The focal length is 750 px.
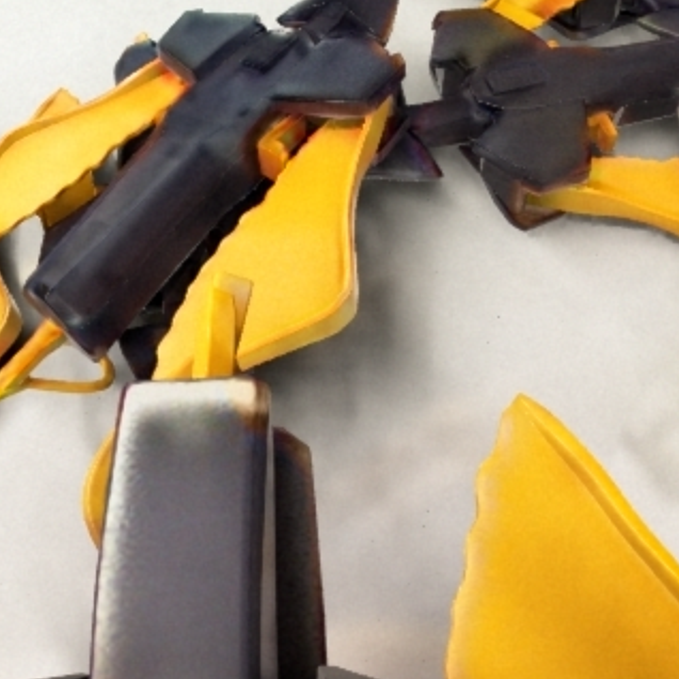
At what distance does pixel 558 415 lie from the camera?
241 mm

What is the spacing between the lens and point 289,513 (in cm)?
11.8

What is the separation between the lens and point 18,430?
0.839ft

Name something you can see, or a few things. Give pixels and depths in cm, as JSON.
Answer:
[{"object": "toy", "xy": [212, 103], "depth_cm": 24.5}]

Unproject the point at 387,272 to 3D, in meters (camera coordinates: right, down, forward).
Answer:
(0.018, -0.025, 0.282)

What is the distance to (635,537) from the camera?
106 mm

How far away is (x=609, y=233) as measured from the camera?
0.283m

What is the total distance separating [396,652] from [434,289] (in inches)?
5.19

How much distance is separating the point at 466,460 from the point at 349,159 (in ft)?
0.342

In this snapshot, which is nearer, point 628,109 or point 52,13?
point 628,109

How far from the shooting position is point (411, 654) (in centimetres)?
20.2

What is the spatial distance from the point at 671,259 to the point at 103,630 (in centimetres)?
25.3

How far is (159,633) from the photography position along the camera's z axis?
0.089m

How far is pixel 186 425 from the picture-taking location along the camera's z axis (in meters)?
0.105

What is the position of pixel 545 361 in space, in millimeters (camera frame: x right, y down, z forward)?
(71, 8, 253)

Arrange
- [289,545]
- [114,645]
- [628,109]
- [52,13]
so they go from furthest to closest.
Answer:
[52,13]
[628,109]
[289,545]
[114,645]

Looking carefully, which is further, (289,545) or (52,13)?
(52,13)
